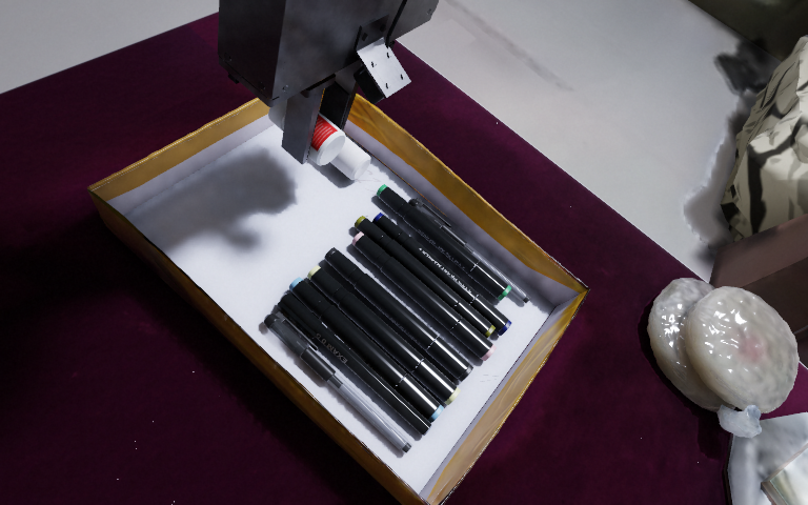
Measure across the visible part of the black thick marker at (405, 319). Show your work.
True size ≈ 12.2 cm
Edge pixels: (352, 272), (468, 375)
Size in the image = √((468 - 352)² + (375 - 272)²) = 155 px
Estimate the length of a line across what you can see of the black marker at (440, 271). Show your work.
True size ≈ 12.2 cm
Edge pixels: (398, 235), (507, 330)
Size in the image = √((507 - 398)² + (330 - 235)²) = 145 px
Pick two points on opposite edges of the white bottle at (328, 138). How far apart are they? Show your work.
True size ≈ 3.4 cm
Edge pixels: (322, 165), (332, 122)
Size in the image = √((332 - 322)² + (165 - 122)²) = 44 px
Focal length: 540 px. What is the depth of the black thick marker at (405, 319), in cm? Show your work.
Distance from the camera = focal length · true size / size in the image = 540 · 12.2 / 155 = 42.5 cm
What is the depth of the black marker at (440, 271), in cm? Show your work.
Distance from the camera = focal length · true size / size in the image = 540 · 12.2 / 145 = 45.4 cm
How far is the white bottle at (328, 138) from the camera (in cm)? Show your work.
Distance from the camera = focal length · true size / size in the image = 540 · 3.4 / 44 = 41.7 cm
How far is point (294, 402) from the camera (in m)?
0.381
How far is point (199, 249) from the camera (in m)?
0.422
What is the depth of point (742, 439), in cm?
48.1
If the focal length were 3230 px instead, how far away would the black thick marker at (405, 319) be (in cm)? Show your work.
Distance from the camera = focal length · true size / size in the image = 3230 · 12.2 / 155 = 254.2 cm
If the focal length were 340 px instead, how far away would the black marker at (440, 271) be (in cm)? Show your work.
Distance from the camera = focal length · true size / size in the image = 340 · 12.2 / 145 = 28.6 cm
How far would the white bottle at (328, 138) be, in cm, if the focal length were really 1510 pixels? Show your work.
Distance from the camera = focal length · true size / size in the image = 1510 · 3.4 / 44 = 116.7 cm
